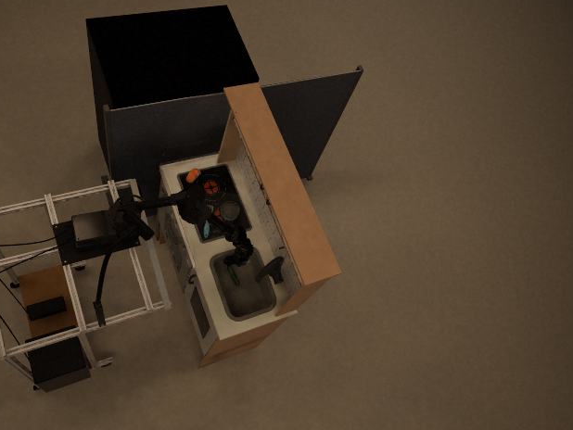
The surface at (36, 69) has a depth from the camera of 2.68 m.
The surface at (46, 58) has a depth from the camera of 2.72 m.
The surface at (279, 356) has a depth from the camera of 2.39 m.
